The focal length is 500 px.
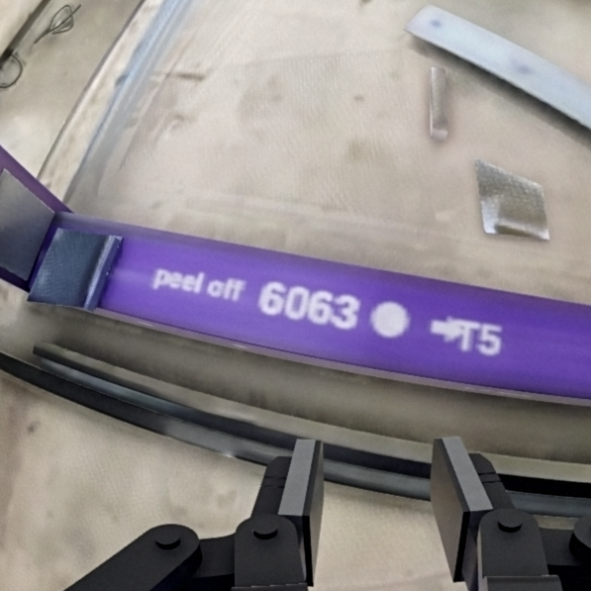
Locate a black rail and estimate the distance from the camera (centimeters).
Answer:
[377,468], 24.4 centimeters

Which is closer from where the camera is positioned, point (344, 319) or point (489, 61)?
point (344, 319)

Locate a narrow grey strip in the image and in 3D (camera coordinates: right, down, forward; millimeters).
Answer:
[435,75], at (92, -147, 301)

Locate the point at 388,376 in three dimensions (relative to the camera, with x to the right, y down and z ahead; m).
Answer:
(0.047, 0.042, 0.250)

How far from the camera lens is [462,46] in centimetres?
29.8

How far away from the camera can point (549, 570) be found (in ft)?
0.255

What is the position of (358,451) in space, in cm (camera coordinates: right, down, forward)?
(3.1, 8.1, 24.7)

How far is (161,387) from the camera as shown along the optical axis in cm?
25.6

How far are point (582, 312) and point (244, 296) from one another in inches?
6.85

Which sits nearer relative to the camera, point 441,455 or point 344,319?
point 441,455

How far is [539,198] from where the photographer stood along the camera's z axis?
0.277m

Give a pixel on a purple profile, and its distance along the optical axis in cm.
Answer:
(219,292), 25.0 cm

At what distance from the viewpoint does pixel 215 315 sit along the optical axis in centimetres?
24.7

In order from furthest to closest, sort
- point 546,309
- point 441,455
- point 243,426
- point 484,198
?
1. point 484,198
2. point 243,426
3. point 546,309
4. point 441,455

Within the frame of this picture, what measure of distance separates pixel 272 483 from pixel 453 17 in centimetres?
33.4

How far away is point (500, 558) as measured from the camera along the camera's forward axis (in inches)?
3.00

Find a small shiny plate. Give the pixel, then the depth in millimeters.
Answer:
(518,195), 279 millimeters

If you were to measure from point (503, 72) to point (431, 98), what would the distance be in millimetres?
55

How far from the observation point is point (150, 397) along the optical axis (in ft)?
0.875

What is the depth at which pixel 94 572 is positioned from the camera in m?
0.076

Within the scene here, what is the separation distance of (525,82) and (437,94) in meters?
0.063
